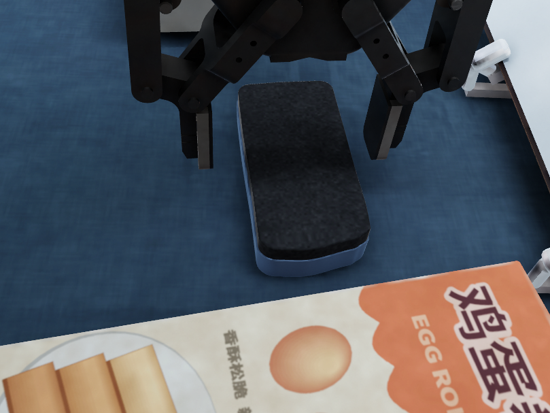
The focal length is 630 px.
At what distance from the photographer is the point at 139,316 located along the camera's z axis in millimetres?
281

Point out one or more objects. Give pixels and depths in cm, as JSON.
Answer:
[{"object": "dark eraser", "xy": [299, 163], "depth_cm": 31.3}]

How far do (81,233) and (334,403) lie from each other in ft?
0.531

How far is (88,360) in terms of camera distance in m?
0.208

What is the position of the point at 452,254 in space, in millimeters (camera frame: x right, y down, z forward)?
(90, 24, 313)

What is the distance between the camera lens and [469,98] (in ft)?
1.282

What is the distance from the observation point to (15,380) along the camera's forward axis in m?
0.202

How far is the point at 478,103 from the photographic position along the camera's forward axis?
0.388 metres

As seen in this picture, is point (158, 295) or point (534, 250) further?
point (534, 250)

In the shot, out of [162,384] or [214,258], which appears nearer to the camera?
[162,384]

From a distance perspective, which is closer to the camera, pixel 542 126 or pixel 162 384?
pixel 162 384

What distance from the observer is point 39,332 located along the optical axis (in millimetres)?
273

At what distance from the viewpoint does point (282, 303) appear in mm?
227

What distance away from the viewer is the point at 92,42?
1.310 feet

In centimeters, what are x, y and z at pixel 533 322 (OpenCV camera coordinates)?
(9.6, 4.3, 22.8)

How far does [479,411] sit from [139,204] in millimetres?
192

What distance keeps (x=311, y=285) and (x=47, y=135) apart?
0.552ft

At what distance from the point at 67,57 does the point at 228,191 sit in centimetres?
14.4
